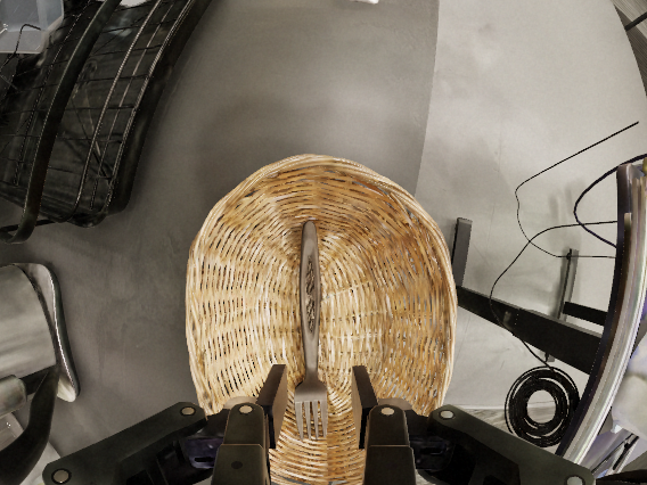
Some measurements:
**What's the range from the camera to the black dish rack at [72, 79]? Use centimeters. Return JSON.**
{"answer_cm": 8.1}

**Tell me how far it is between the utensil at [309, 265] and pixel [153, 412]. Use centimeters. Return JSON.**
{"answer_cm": 22.0}

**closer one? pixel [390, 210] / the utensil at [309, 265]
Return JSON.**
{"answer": "pixel [390, 210]"}

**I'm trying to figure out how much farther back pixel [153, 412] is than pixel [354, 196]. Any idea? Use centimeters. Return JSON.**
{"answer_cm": 4.9}

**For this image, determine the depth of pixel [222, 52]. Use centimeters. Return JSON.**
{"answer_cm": 20.0}

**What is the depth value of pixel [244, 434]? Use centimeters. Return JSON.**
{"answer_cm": 6.5}

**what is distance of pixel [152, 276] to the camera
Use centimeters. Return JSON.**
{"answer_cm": 20.3}

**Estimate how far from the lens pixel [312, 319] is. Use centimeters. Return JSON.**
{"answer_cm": 18.3}

